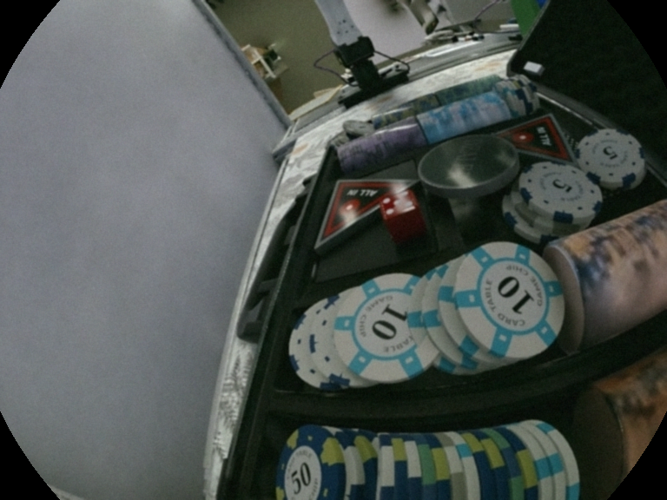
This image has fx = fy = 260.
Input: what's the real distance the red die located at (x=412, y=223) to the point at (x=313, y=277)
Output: 5.8 centimeters
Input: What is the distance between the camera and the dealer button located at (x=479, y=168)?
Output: 9.7 centimeters
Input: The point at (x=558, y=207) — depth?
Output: 6.9 centimeters
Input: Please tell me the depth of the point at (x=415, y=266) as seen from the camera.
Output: 10.2 centimeters
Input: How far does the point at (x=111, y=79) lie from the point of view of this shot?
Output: 19.8 centimeters
